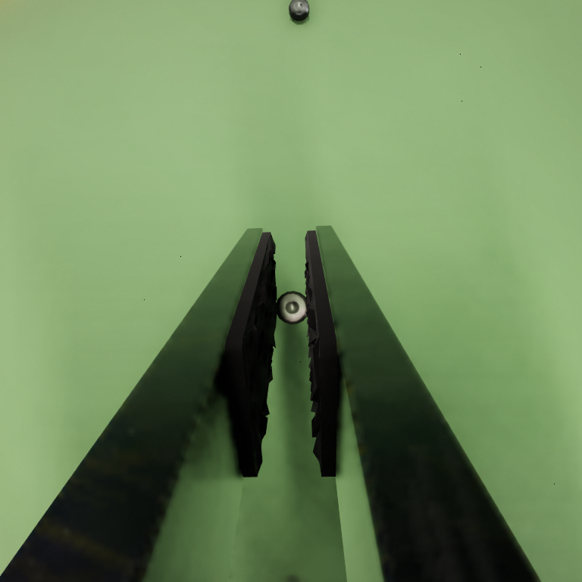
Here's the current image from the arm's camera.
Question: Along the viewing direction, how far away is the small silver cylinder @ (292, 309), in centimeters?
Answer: ~9.4 cm

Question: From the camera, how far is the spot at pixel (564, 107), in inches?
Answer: ~5.8 in

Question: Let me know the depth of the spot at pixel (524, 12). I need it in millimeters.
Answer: ~152 mm

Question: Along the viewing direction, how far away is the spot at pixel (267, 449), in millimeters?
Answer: ~135 mm

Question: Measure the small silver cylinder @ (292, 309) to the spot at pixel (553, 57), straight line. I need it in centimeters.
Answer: ~15.8 cm

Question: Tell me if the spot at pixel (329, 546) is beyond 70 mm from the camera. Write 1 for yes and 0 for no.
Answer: 1

